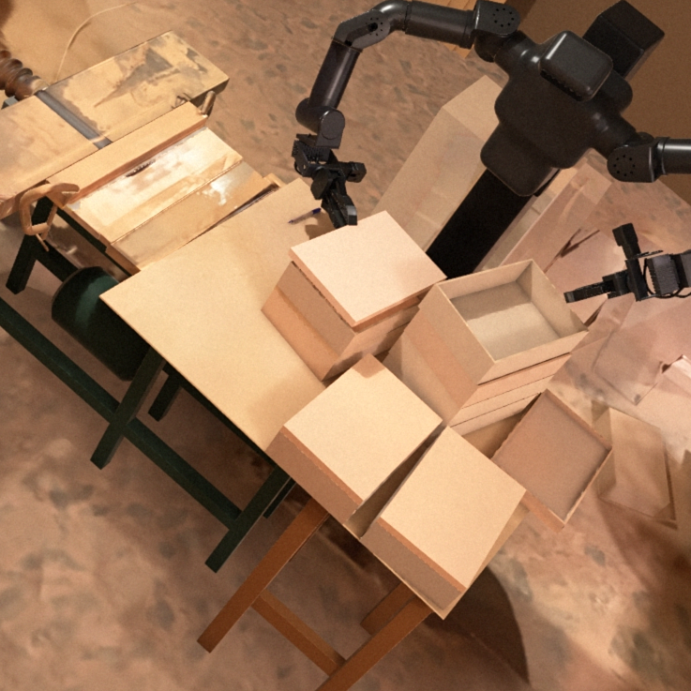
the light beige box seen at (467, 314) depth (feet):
9.1
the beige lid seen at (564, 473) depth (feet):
9.6
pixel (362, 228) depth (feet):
9.4
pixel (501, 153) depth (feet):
9.9
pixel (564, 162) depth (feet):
9.5
